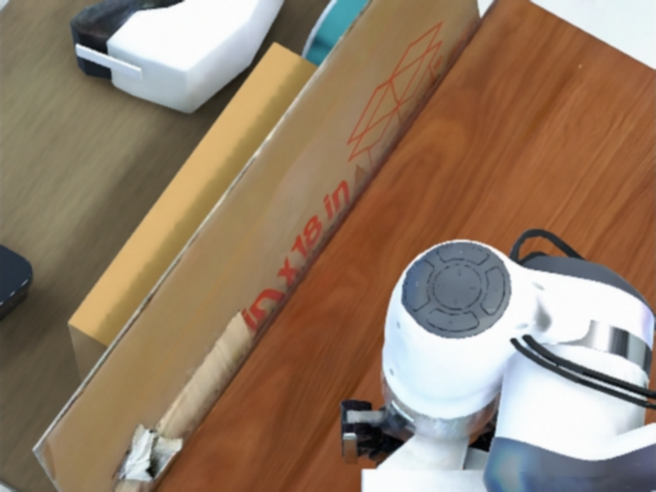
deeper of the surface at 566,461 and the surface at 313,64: the surface at 313,64
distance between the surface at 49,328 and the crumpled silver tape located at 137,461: 27 cm
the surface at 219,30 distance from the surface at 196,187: 25 cm
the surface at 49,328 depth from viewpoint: 215 cm
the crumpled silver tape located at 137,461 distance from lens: 192 cm
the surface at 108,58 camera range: 218 cm
